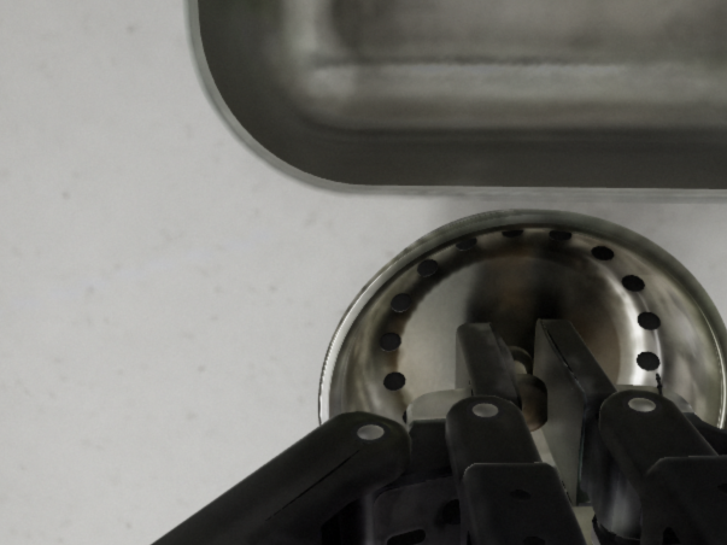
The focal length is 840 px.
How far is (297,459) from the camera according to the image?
0.117m

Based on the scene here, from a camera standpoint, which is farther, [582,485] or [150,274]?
[150,274]

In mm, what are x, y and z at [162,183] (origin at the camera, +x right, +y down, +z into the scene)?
(-54, -24, 223)

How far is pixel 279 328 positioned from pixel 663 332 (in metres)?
0.107

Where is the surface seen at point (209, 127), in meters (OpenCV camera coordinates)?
(-0.040, -0.038, 0.218)

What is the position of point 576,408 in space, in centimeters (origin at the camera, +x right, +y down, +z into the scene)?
(3.6, 2.3, 14.2)

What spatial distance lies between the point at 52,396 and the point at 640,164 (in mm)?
208

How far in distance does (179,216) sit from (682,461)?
0.155 meters

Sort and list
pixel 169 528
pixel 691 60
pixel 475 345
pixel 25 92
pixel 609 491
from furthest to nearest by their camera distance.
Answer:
pixel 691 60 > pixel 169 528 > pixel 25 92 > pixel 475 345 > pixel 609 491

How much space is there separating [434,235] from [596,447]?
45mm

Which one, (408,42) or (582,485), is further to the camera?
(408,42)

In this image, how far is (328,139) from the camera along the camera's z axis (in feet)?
1.089

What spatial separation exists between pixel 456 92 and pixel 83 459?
20.9cm

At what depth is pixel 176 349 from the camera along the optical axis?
0.239 metres

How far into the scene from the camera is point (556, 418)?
156mm

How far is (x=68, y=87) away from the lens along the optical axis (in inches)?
8.50

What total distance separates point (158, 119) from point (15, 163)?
0.041 m

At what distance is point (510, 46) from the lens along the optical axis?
0.354 meters

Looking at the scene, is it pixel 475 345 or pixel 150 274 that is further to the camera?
pixel 150 274

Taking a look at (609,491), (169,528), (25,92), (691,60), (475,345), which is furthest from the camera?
(691,60)

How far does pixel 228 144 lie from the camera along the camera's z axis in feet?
0.719

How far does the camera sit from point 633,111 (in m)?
0.350

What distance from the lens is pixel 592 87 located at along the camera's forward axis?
0.354 metres
